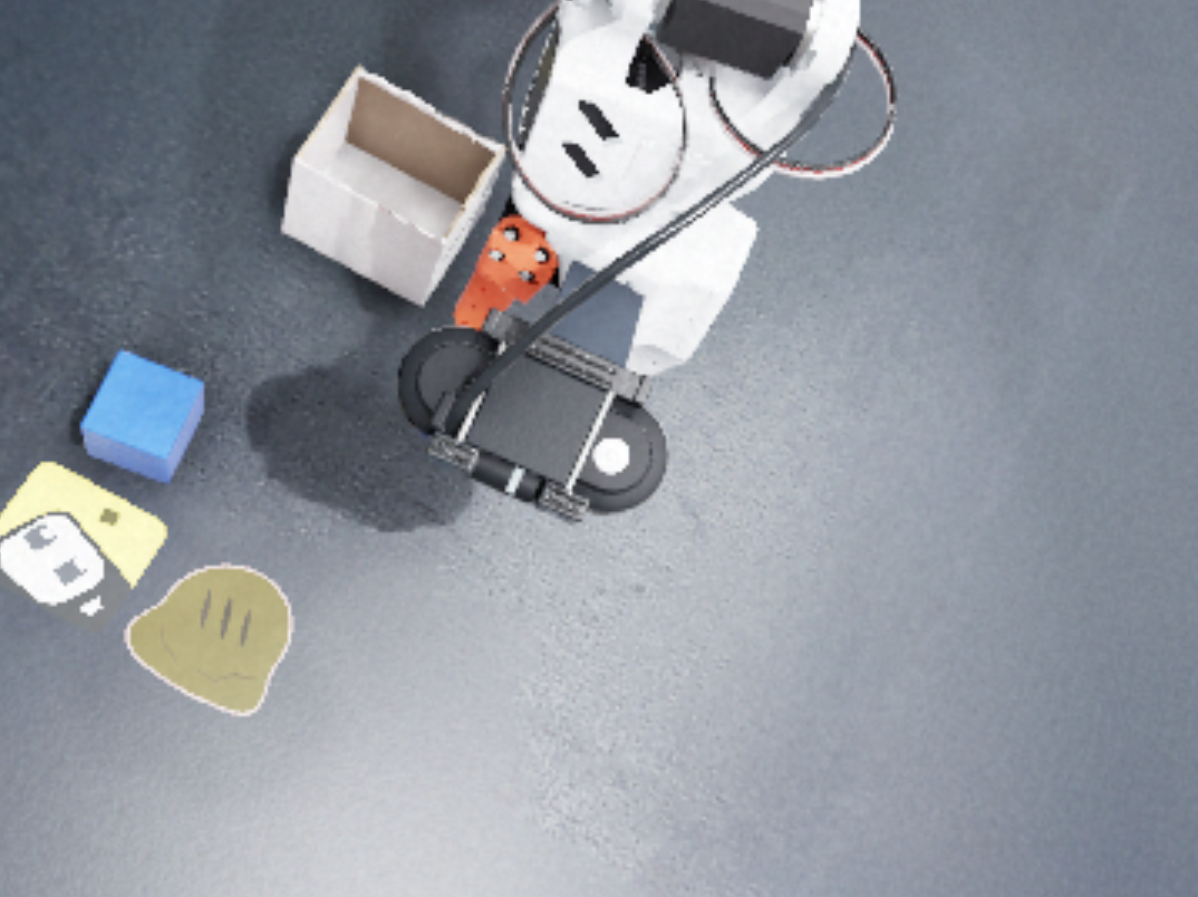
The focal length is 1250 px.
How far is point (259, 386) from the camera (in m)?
0.455
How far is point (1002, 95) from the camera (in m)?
0.621
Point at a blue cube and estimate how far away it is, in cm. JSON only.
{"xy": [152, 433], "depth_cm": 40.9}
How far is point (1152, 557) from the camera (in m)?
0.564
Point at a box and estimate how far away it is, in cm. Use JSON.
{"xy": [396, 165], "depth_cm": 49.6}
